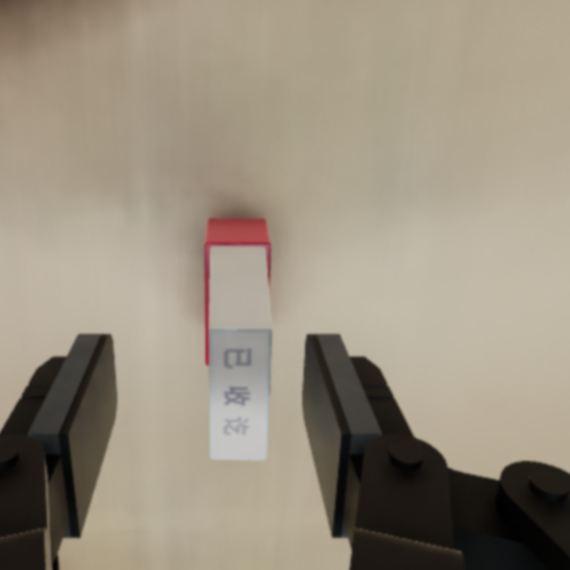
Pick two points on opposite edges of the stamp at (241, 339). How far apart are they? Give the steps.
True size ≈ 1.3 cm
Edge pixels: (205, 339), (271, 339)
Apparent size = 271 - 205 = 66 px
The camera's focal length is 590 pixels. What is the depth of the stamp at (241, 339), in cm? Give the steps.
Depth = focal length · true size / apparent size = 590 · 1.3 / 66 = 11.6 cm
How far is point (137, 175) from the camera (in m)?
0.172
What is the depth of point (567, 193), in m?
0.172
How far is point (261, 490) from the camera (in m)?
0.214
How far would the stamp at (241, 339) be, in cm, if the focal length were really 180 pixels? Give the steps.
Depth = focal length · true size / apparent size = 180 · 1.3 / 66 = 3.5 cm
